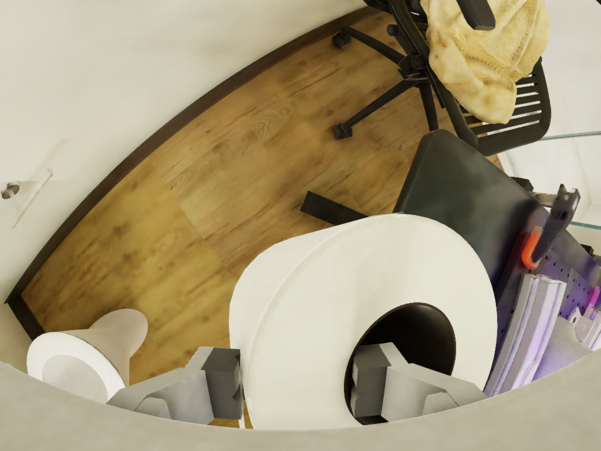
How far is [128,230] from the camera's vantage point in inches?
36.05

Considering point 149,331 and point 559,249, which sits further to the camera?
point 149,331

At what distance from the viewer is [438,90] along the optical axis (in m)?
0.479

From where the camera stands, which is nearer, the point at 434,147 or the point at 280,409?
the point at 280,409

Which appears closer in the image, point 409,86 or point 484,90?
point 484,90

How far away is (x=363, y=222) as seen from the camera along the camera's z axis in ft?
0.275

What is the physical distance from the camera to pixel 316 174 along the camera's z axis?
0.965 meters

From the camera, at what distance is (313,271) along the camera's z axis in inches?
3.02

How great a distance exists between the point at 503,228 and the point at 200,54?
679 millimetres

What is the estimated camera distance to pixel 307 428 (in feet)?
0.233

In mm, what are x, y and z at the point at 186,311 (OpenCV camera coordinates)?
(-429, 323, 979)

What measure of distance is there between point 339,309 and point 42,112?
1.865ft

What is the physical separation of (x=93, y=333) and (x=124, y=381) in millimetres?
179

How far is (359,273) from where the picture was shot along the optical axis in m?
0.080

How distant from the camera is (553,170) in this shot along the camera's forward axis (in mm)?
1087

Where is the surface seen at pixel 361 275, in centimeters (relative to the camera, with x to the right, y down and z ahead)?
(1.8, 1.5, 8.1)

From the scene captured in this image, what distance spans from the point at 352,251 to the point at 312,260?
12 millimetres
